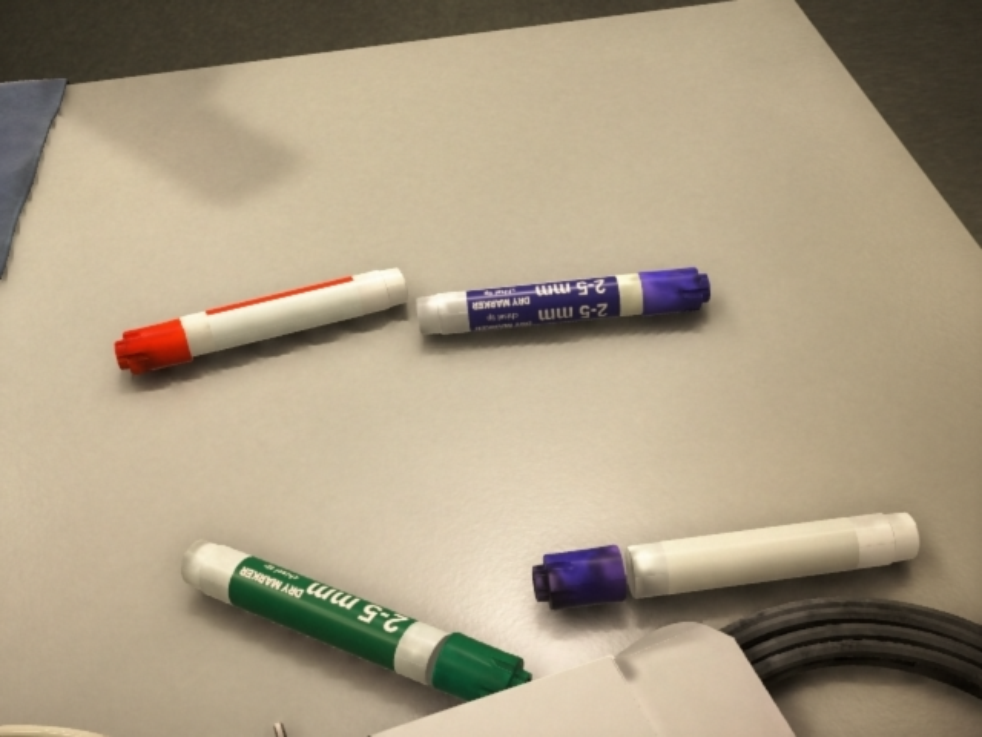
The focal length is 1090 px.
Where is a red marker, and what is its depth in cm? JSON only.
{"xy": [232, 324], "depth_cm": 44.9}
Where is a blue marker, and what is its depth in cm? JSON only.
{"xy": [461, 317], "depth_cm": 44.8}
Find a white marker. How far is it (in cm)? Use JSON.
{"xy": [686, 571], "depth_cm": 35.3}
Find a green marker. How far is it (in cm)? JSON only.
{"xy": [286, 608], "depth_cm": 35.2}
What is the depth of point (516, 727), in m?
0.301
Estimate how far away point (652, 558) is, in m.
0.354
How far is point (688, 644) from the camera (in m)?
0.322
